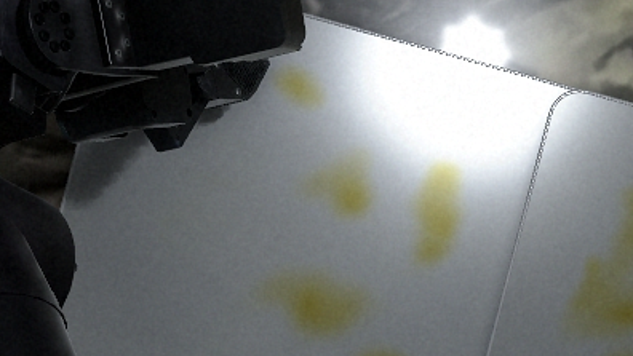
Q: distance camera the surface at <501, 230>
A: 0.802 metres.
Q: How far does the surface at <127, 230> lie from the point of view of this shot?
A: 0.789 metres.
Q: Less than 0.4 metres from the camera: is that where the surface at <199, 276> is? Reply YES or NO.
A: NO.
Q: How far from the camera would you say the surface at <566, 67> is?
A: 0.811 metres.
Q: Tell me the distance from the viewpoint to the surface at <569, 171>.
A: 0.802 metres.
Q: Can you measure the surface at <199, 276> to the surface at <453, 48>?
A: 0.222 metres.
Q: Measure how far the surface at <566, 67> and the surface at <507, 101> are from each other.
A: 0.047 metres.
